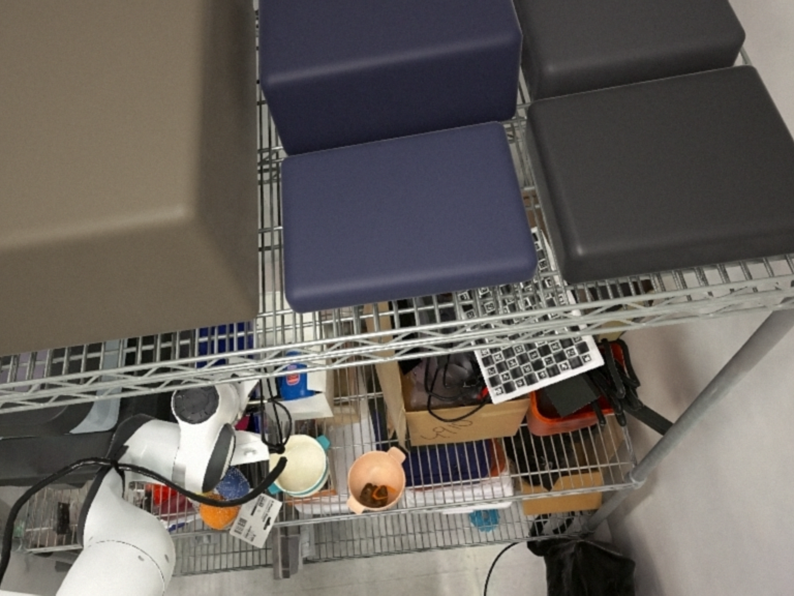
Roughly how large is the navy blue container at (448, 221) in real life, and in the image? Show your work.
Actual span ≈ 23.5 cm
Opposite edges: (282, 234), (523, 199)
Apparent span = √((523 - 282)² + (234 - 199)²) = 244 px
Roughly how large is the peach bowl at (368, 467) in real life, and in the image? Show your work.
Actual span ≈ 12.4 cm
Opposite edges: (375, 451), (375, 510)
Apparent span = 510 - 451 = 59 px
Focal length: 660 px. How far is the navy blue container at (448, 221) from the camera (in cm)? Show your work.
Depth = focal length · actual span / apparent span = 660 · 23.5 / 244 = 63.6 cm
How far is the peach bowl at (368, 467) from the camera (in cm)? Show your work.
Depth = focal length · actual span / apparent span = 660 · 12.4 / 59 = 138.7 cm
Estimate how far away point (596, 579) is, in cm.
157.5
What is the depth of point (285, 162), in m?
0.70
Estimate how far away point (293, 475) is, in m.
1.44
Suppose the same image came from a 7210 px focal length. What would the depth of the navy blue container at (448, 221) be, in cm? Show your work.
Depth = focal length · actual span / apparent span = 7210 · 23.5 / 244 = 694.4 cm
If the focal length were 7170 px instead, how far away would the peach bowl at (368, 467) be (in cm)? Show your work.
Depth = focal length · actual span / apparent span = 7170 · 12.4 / 59 = 1506.9 cm
